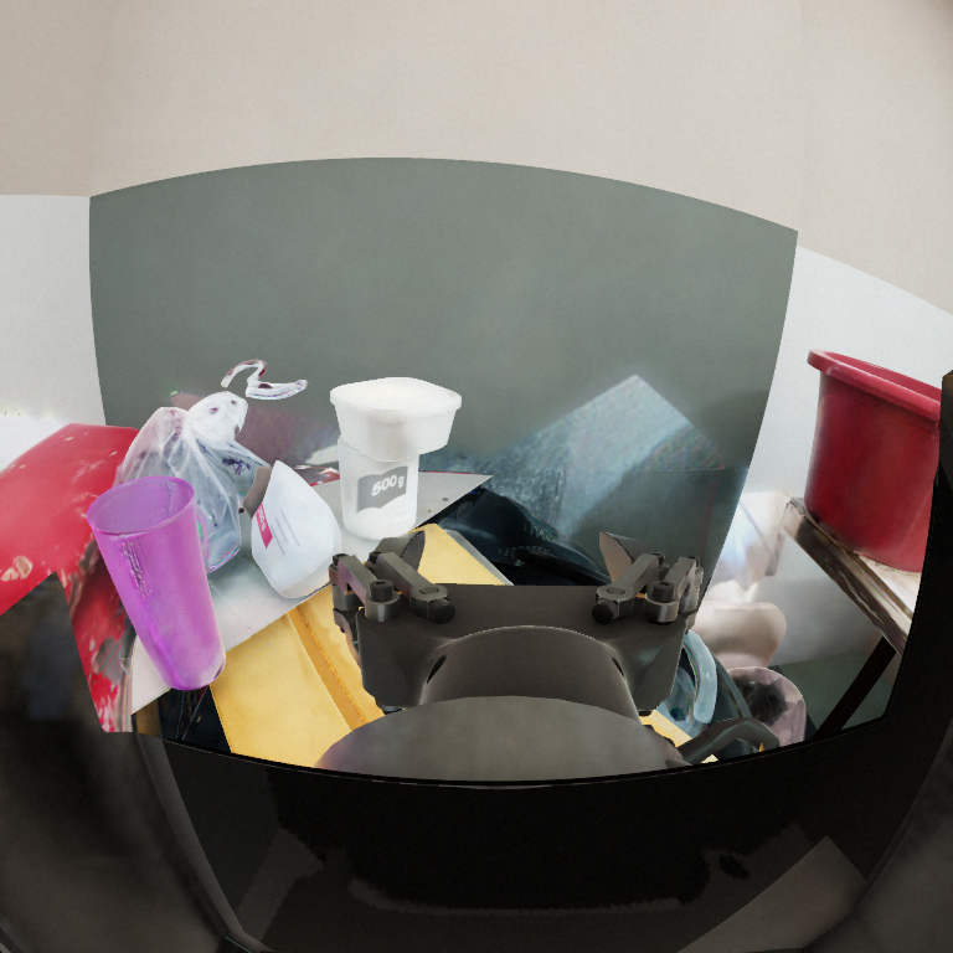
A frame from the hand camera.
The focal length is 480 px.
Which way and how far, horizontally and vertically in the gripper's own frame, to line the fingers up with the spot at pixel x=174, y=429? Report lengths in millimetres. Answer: The in-plane displacement from the gripper axis to the spot at pixel x=174, y=429 amounts to 343 mm left and 40 mm up.
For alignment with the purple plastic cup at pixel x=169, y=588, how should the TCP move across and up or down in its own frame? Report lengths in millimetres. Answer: Go 227 mm left and 52 mm down.
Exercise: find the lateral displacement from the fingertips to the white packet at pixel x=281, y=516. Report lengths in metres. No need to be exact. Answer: Just about 0.20 m left.
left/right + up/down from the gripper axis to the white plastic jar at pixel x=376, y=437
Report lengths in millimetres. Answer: Move the gripper 127 mm left and 25 mm up.
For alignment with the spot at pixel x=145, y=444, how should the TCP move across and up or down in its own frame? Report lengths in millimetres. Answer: The sideways and vertical offset from the gripper's axis to the spot at pixel x=145, y=444 is 366 mm left and 28 mm up.
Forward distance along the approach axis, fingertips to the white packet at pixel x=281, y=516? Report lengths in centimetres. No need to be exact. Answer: 14 cm along the approach axis.
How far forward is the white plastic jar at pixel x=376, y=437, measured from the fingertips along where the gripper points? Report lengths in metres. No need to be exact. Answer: Still 0.22 m.
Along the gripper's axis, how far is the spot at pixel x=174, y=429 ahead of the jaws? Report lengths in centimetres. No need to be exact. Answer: The spot at pixel x=174, y=429 is 19 cm ahead.
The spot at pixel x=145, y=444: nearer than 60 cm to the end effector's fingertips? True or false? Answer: True
